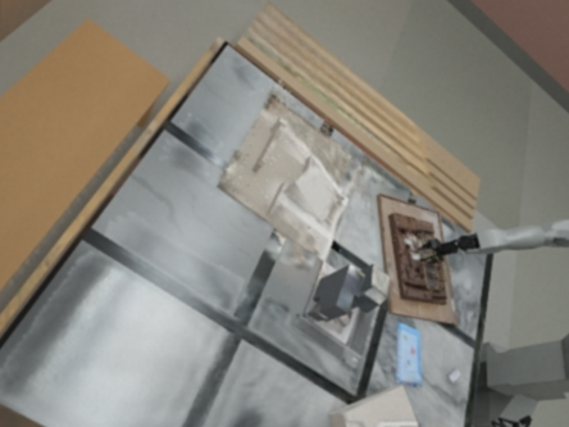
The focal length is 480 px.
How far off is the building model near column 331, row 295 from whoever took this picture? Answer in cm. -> 186 centimetres
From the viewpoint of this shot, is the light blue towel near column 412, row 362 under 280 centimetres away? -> Yes
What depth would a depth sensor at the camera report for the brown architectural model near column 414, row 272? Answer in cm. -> 232 centimetres
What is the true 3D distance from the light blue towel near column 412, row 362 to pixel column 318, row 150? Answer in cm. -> 108 centimetres
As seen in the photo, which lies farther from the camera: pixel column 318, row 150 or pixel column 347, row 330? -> Pixel column 318, row 150
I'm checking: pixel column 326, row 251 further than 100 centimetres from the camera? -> Yes
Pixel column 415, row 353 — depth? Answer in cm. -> 215 centimetres
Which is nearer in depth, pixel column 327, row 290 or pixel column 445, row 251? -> Pixel column 327, row 290
